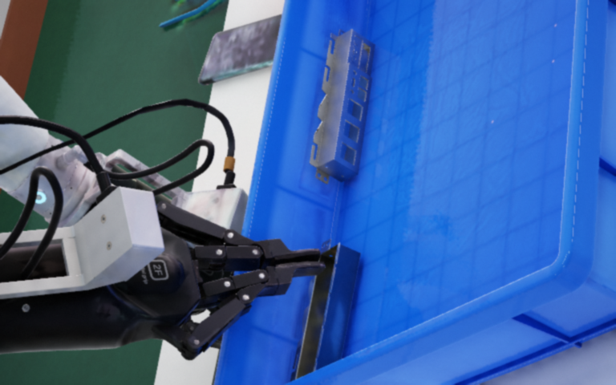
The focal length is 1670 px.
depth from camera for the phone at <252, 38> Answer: It's 2075 millimetres away.
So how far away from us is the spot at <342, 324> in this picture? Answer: Close to 1179 millimetres.
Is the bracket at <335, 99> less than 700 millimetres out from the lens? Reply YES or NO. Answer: NO.
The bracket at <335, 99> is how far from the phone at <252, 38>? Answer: Estimated: 800 millimetres.
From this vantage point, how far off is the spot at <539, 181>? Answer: Roughly 1071 millimetres.
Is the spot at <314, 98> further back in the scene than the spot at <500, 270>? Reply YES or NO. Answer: YES.
